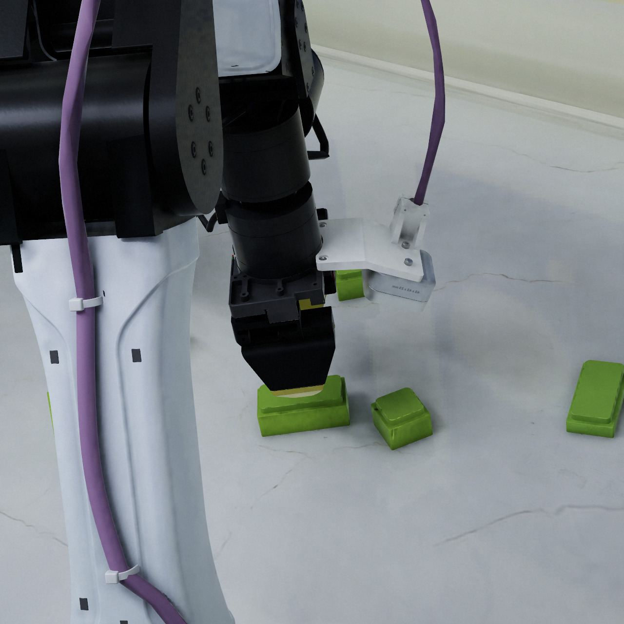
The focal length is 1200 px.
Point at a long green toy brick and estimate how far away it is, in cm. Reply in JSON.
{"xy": [600, 402], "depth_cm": 80.8}
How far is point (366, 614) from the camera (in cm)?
71.4
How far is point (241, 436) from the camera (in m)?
0.858
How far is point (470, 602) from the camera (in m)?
0.709
